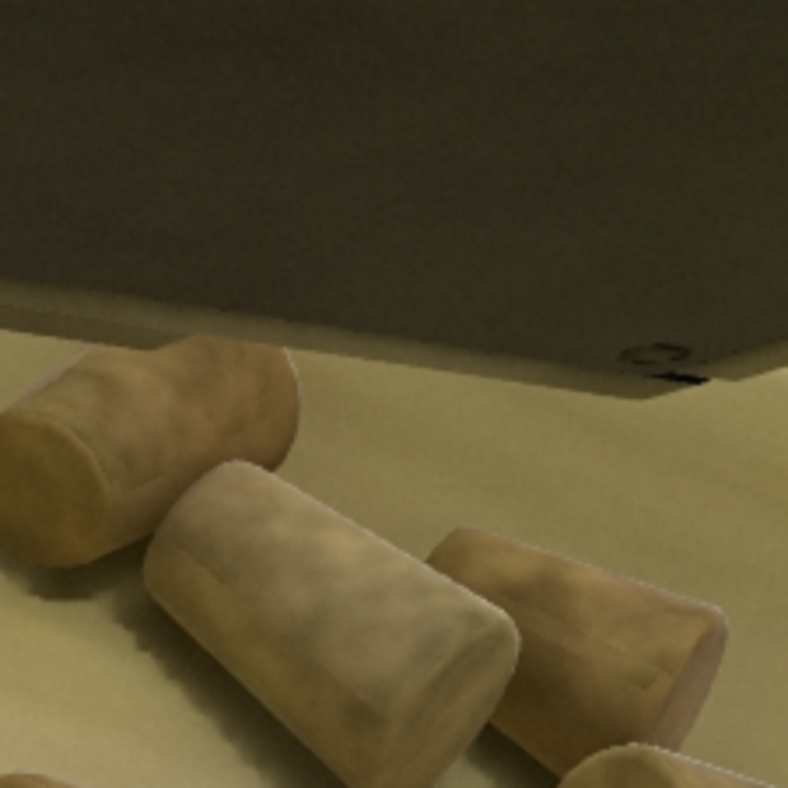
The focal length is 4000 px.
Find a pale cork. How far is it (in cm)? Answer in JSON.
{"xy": [285, 628], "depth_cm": 35.4}
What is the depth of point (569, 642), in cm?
37.1
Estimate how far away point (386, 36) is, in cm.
17.8
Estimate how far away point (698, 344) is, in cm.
23.8
